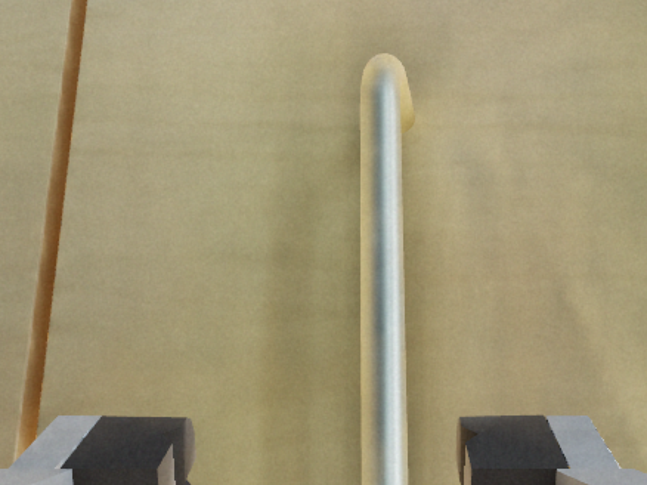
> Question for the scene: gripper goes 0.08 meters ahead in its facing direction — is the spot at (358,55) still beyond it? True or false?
true
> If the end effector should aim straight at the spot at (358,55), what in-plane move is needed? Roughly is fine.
right 0.00 meters, up 0.05 meters
